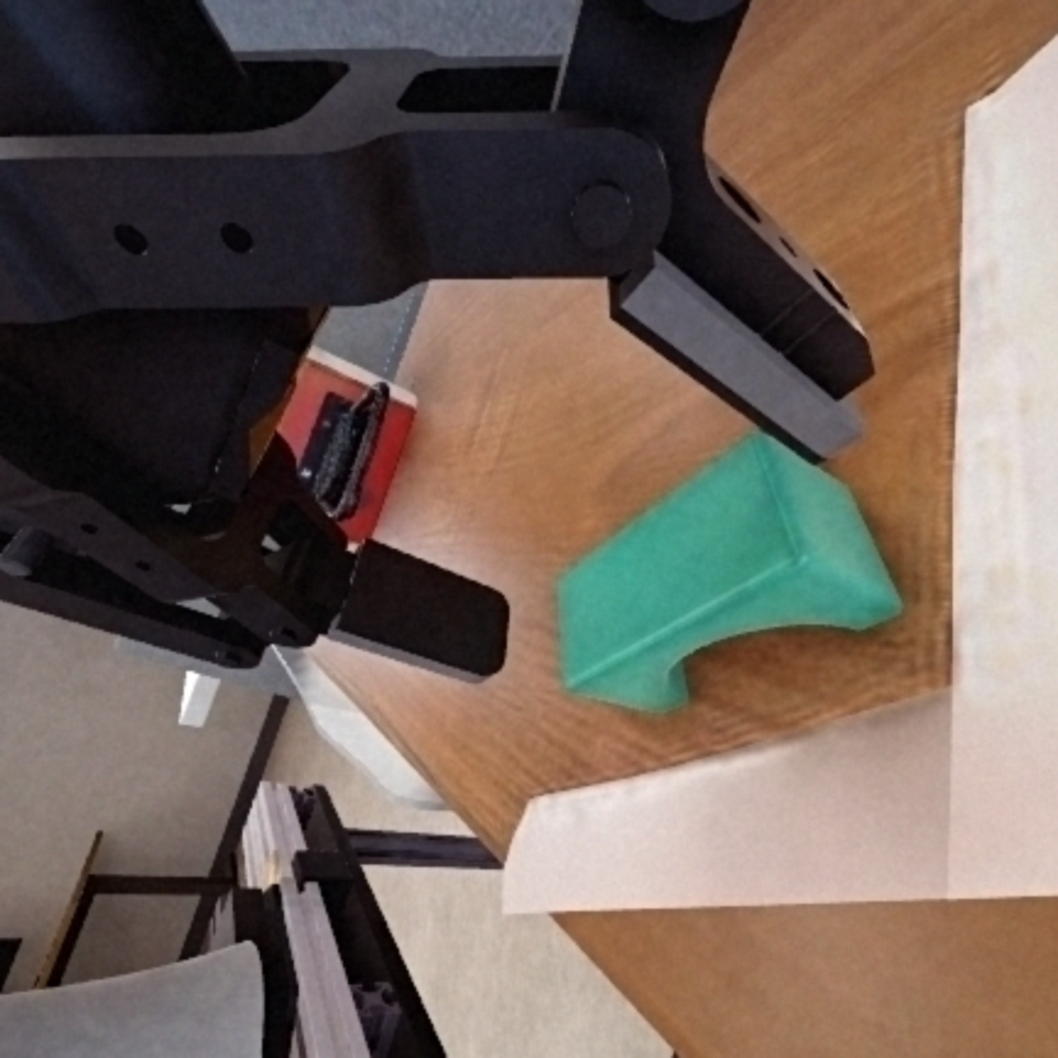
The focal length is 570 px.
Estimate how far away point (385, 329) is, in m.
0.661
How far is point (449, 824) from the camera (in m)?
1.502
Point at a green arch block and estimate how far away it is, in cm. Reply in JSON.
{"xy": [750, 513], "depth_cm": 9.3}
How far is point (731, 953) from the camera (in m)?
0.102
